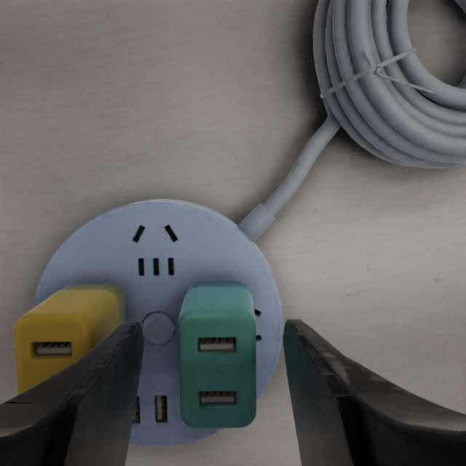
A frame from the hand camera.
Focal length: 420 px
The depth of the teal plug at pixel x=202, y=322 is 13.6 centimeters.
Width-wise, the teal plug at pixel x=202, y=322 comes in at 2.5 centimeters.
The real-world length of the teal plug at pixel x=202, y=322 comes to approximately 5.4 centimeters.
